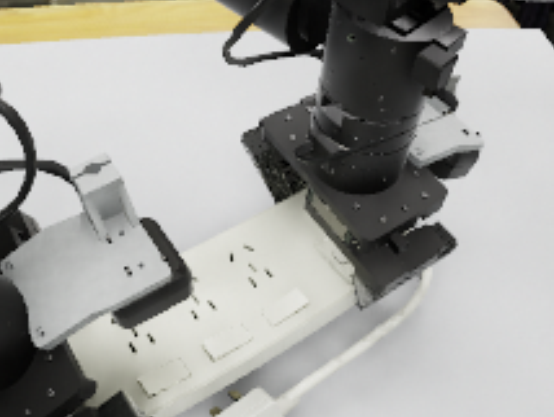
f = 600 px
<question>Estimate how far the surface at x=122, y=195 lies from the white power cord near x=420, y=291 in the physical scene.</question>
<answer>~223 mm</answer>
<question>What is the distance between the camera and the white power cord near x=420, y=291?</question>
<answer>~398 mm</answer>
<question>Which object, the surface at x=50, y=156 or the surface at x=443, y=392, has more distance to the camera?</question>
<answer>the surface at x=50, y=156</answer>
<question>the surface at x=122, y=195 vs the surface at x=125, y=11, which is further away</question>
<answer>the surface at x=125, y=11</answer>
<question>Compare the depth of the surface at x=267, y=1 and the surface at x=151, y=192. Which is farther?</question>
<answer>the surface at x=151, y=192</answer>
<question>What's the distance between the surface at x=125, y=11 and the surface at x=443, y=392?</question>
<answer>~509 mm</answer>
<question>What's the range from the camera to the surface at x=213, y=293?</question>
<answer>~376 mm</answer>
